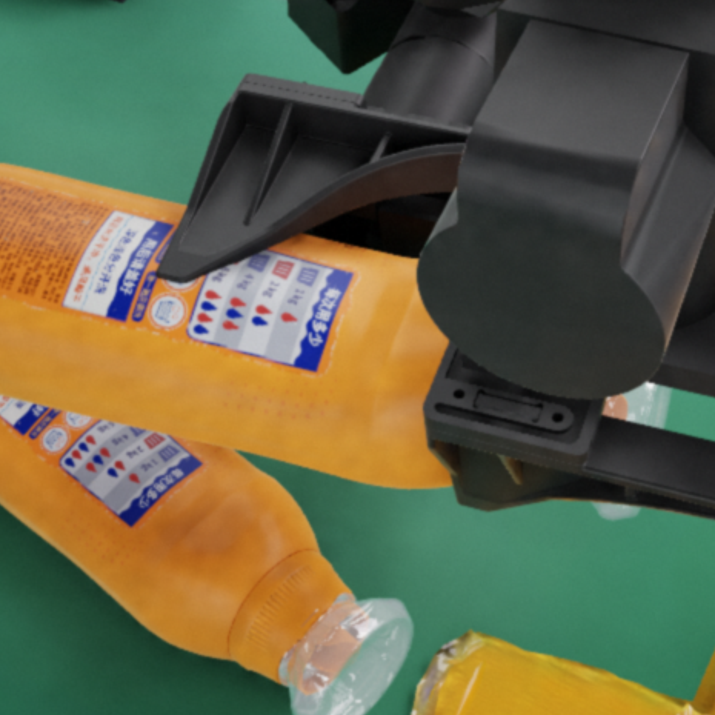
From the lens, the point at 219,377 is about 19 inches away.
Measured from the camera, the closer of the point at 706,297 and the point at 552,557 is the point at 706,297.
The point at 643,139 sits 11 inches from the camera.
The distance from the camera to the point at 223,626 is 23 inches.
The point at 645,483 is at a depth of 16 inches.
